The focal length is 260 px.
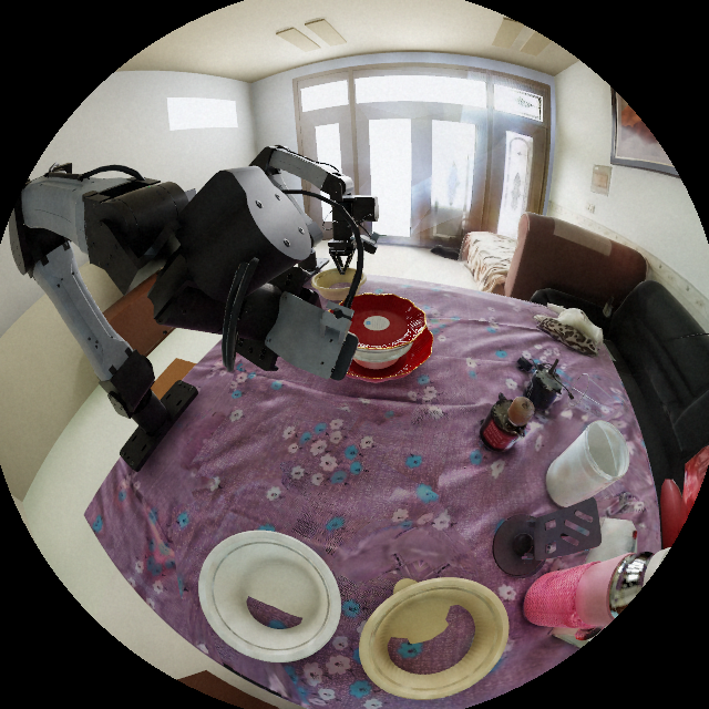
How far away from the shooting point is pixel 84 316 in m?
0.195

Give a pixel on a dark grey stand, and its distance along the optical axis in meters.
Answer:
(522,552), 0.197 meters

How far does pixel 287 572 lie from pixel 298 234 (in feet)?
1.124

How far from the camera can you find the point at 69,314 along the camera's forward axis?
173mm

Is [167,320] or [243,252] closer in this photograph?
[243,252]

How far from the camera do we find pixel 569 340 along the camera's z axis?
0.476 m

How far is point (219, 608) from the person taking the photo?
0.148m

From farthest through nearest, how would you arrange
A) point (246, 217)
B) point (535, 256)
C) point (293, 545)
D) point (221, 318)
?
point (535, 256) > point (293, 545) > point (221, 318) > point (246, 217)

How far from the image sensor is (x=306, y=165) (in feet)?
1.761

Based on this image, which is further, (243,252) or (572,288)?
(572,288)

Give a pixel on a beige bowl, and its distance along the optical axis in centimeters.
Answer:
(429, 607), 17.7 centimeters

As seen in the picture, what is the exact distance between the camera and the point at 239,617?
154 millimetres

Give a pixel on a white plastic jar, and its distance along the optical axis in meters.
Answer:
[579, 481], 0.200 meters

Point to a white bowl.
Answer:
(229, 577)

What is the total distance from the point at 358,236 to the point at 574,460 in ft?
1.184

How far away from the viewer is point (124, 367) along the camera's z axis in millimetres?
255

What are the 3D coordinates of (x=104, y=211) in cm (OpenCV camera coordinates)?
(-16.1, -9.2, 8.8)

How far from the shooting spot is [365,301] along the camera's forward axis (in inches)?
19.76

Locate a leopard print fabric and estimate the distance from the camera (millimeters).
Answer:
[559,331], 501 millimeters

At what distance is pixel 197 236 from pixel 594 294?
6.587 ft

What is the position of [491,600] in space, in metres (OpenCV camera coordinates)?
(0.138, 0.248, 0.144)

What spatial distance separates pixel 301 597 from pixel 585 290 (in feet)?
6.496
